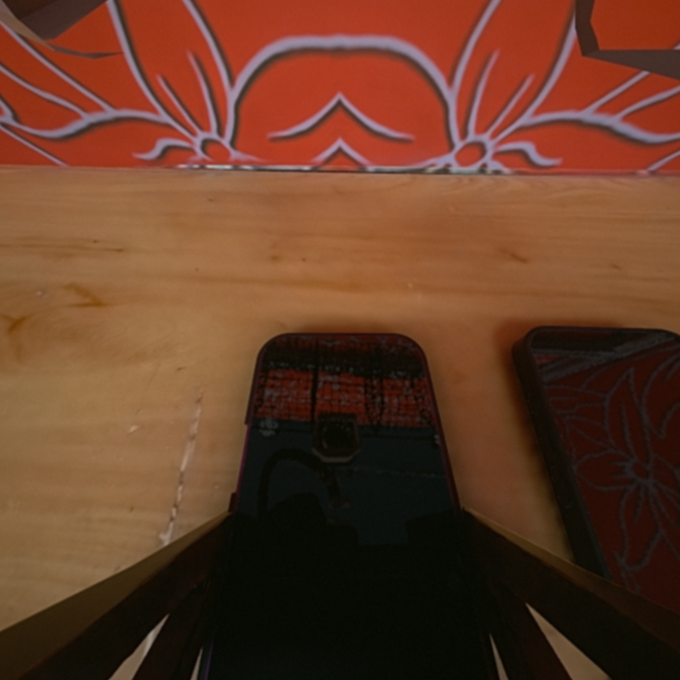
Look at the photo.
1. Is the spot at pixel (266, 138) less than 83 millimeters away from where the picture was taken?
Nope
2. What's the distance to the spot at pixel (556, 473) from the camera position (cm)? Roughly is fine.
8 centimeters
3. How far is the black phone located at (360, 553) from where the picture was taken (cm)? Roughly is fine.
7 centimeters
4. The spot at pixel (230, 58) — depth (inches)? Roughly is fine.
6 inches
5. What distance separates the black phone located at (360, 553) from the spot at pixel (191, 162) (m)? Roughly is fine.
0.32 meters
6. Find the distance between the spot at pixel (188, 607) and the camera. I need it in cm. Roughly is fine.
5 centimeters
